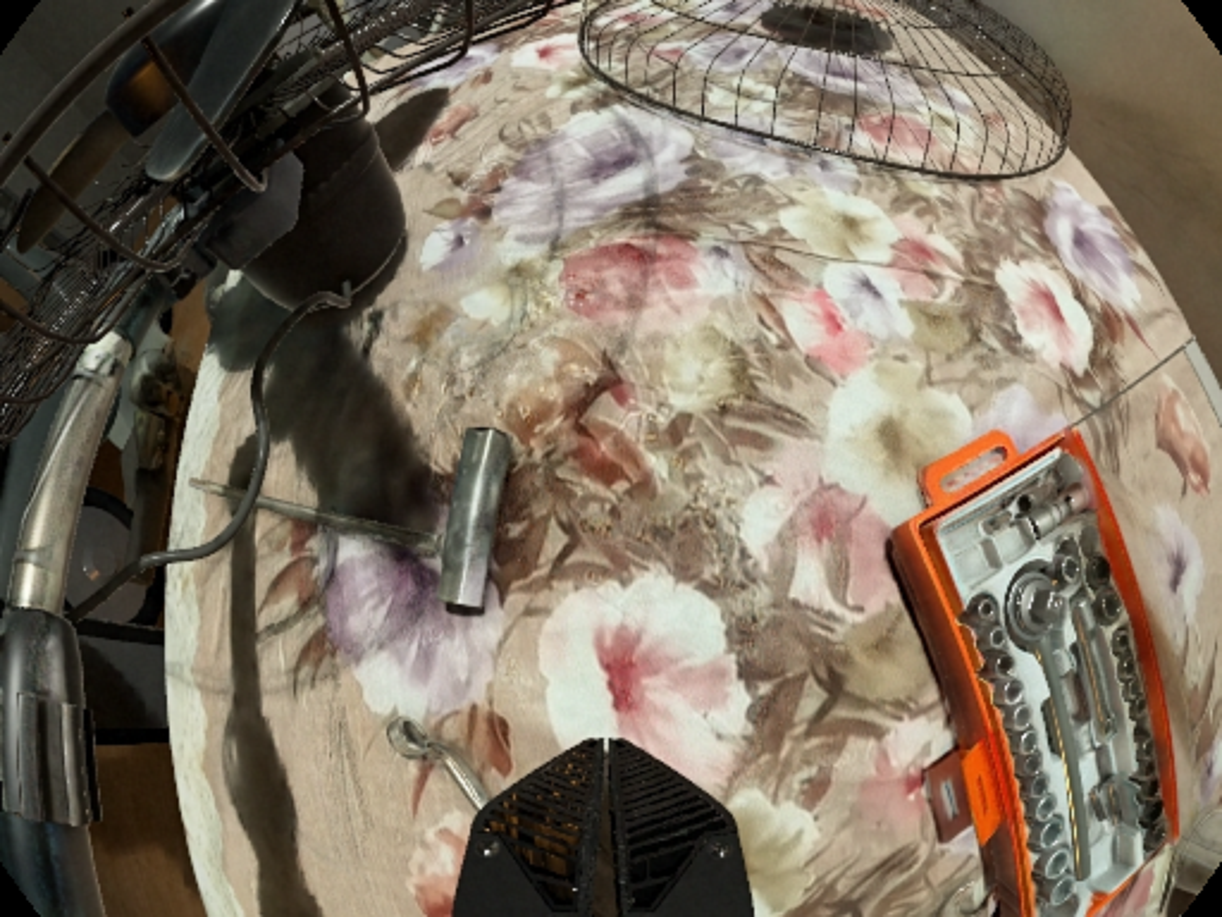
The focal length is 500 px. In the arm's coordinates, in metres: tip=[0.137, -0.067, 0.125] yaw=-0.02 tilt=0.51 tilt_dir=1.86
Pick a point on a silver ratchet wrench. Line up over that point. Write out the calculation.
Silver ratchet wrench: at (1032, 629)
Spot straight below the gripper: (631, 714)
Error right in the picture ~ 0.170 m
Error up in the picture ~ 0.020 m
Picture right, in the arm's axes = (cos(yaw), sin(yaw)) = (cos(-0.02), sin(-0.02)) = (1.000, -0.020)
Picture up, in the arm's axes = (-sin(yaw), cos(yaw)) = (0.020, 1.000)
Move = error right * picture right + error up * picture up = 0.170 * (1.000, -0.020) + 0.020 * (0.020, 1.000) = (0.170, 0.017) m
New position = tip + move = (0.137, -0.067) + (0.170, 0.017) = (0.307, -0.050) m
Length of the move = sqrt(0.170**2 + 0.017**2) = 0.171 m
Already lined up (within 0.02 m)? 0.171 >= 0.02, so no
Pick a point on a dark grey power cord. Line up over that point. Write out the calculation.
Dark grey power cord: at (201, 550)
Spot straight below the gripper: (631, 714)
Error right in the picture ~ -0.155 m
Error up in the picture ~ 0.053 m
Picture right, in the arm's axes = (cos(yaw), sin(yaw)) = (cos(-0.02), sin(-0.02)) = (1.000, -0.020)
Picture up, in the arm's axes = (-sin(yaw), cos(yaw)) = (0.020, 1.000)
Move = error right * picture right + error up * picture up = -0.155 * (1.000, -0.020) + 0.053 * (0.020, 1.000) = (-0.154, 0.056) m
New position = tip + move = (0.137, -0.067) + (-0.154, 0.056) = (-0.017, -0.011) m
Length of the move = sqrt((-0.154)**2 + 0.056**2) = 0.164 m
Already lined up (within 0.02 m)? 0.164 >= 0.02, so no
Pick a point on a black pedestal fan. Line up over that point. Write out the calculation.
Black pedestal fan: at (323, 175)
Spot straight below the gripper: (631, 714)
Error right in the picture ~ -0.147 m
Error up in the picture ~ 0.248 m
Picture right, in the arm's axes = (cos(yaw), sin(yaw)) = (cos(-0.02), sin(-0.02)) = (1.000, -0.020)
Picture up, in the arm's axes = (-sin(yaw), cos(yaw)) = (0.020, 1.000)
Move = error right * picture right + error up * picture up = -0.147 * (1.000, -0.020) + 0.248 * (0.020, 1.000) = (-0.142, 0.251) m
New position = tip + move = (0.137, -0.067) + (-0.142, 0.251) = (-0.005, 0.184) m
Length of the move = sqrt((-0.142)**2 + 0.251**2) = 0.288 m
Already lined up (within 0.02 m)? 0.288 >= 0.02, so no
